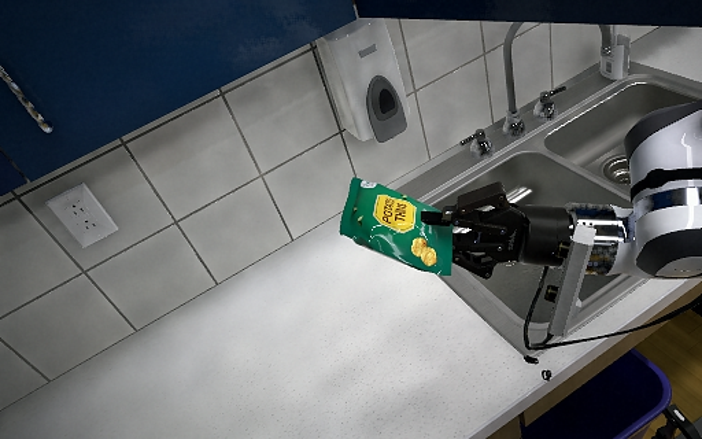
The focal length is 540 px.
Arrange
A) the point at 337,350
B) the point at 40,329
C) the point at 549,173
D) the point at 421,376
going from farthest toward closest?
1. the point at 549,173
2. the point at 40,329
3. the point at 337,350
4. the point at 421,376

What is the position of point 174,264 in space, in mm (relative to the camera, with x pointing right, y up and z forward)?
(-381, -96, 1171)

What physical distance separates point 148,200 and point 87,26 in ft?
1.83

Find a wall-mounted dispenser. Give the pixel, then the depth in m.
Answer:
(384, 115), 1.106 m

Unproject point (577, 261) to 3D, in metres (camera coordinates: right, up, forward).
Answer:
(0.242, -0.045, 0.578)

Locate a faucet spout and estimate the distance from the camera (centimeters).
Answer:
(510, 34), 117.5 centimeters

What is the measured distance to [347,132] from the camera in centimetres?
121.8

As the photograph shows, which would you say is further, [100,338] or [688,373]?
[688,373]

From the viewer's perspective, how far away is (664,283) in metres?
0.94

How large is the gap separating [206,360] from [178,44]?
697mm

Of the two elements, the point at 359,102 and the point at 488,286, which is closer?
the point at 359,102

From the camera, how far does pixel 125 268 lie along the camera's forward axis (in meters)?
1.12

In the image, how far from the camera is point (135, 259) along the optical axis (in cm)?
112.2

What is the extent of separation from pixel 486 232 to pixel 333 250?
605 mm

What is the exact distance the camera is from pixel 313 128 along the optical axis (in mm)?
1170

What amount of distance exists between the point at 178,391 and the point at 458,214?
69.9cm

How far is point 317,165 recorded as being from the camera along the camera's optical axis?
1.22 meters

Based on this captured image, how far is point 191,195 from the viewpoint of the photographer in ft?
3.64

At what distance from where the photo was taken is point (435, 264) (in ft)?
2.16
